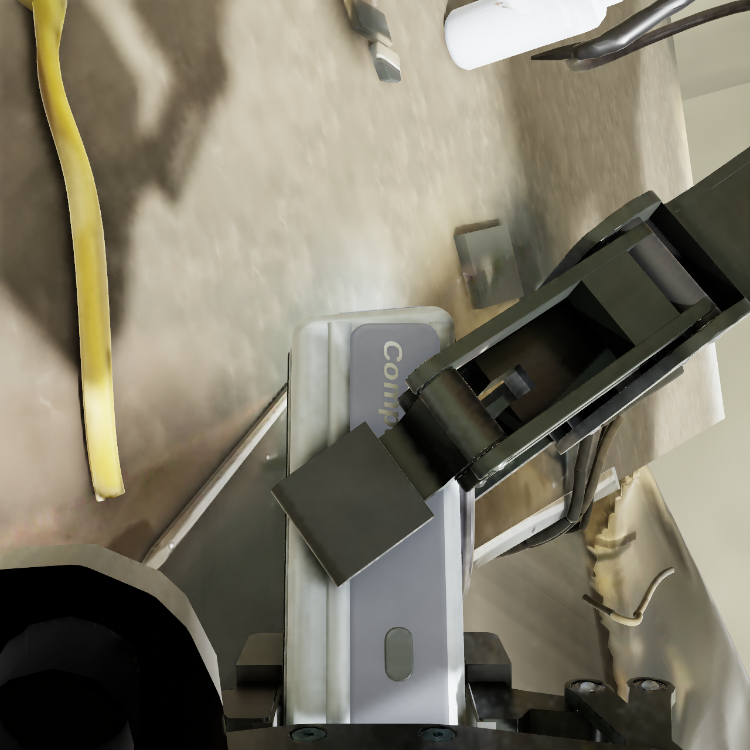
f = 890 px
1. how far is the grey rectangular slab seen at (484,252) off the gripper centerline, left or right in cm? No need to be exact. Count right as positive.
7
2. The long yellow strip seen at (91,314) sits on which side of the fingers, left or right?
left
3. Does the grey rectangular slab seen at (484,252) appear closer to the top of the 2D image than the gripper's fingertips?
yes
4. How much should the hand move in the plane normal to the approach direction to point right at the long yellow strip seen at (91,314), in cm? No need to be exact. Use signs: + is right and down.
(-10, -8)
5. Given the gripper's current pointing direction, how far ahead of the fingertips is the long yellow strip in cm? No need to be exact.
14
